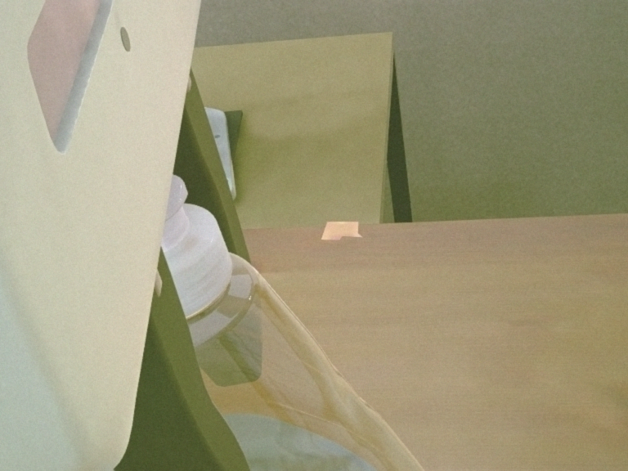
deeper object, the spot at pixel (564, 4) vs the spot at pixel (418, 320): the spot at pixel (564, 4)
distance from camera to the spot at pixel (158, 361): 200 millimeters
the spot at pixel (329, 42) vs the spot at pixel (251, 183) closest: the spot at pixel (251, 183)
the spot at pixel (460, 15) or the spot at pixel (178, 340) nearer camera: the spot at pixel (178, 340)
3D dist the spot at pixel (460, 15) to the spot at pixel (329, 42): 235 millimeters
